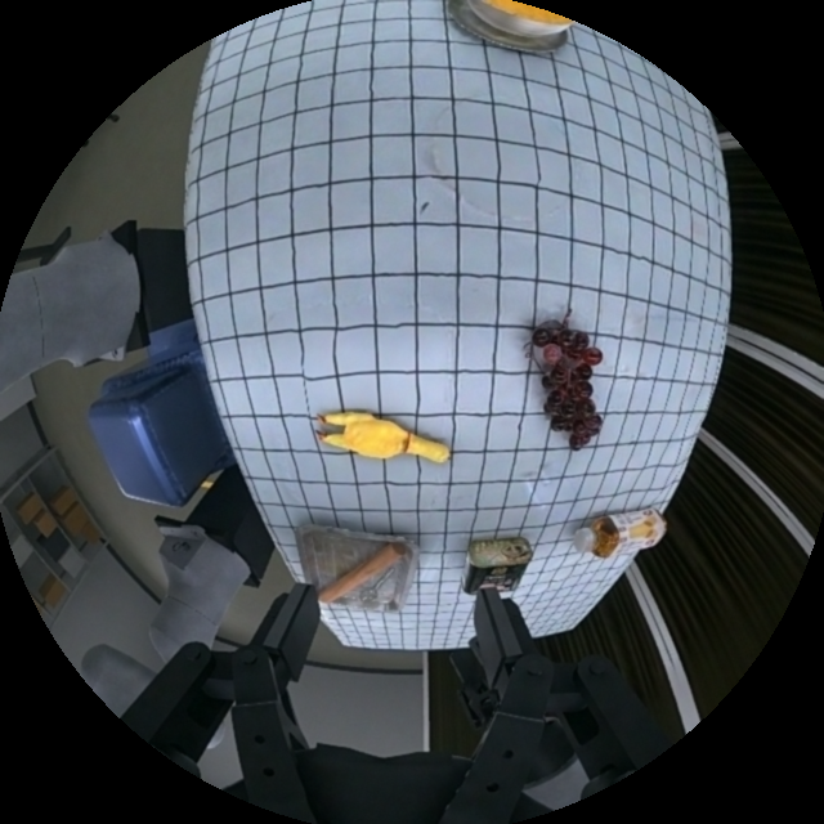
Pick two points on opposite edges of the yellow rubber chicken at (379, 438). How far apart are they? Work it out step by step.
Physical span ≈ 13.9 cm
Edge pixels: (318, 418), (444, 460)
Span in the image = sqrt((444 - 318)^2 + (460 - 418)^2) = 133 px
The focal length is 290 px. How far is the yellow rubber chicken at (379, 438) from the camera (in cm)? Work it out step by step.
Depth = focal length * physical span / span in the image = 290 * 13.9 / 133 = 30.3 cm
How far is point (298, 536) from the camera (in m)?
0.374
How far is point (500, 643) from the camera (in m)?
0.067
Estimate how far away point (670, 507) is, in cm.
66.2
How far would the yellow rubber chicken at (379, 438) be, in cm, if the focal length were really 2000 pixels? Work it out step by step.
Depth = focal length * physical span / span in the image = 2000 * 13.9 / 133 = 209.0 cm
